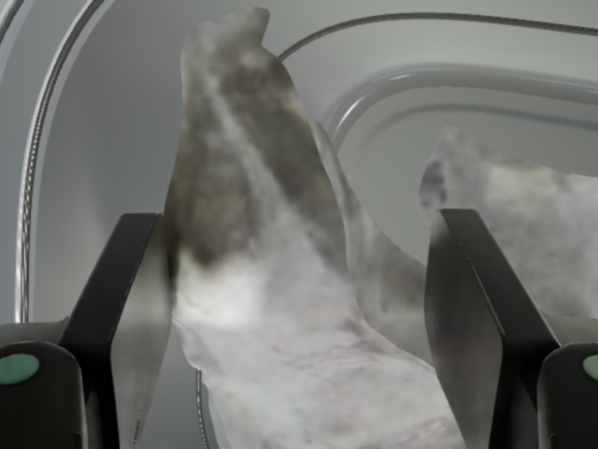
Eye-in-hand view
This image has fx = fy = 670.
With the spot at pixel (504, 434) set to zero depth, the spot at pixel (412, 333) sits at 4.4 cm.
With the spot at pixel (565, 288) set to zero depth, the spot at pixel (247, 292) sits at -3.2 cm.
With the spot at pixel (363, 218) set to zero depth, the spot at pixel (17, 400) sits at -5.6 cm.
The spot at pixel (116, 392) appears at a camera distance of 7.5 cm.
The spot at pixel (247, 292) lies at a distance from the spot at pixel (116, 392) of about 3.5 cm.
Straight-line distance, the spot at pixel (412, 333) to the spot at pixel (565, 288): 3.8 cm.
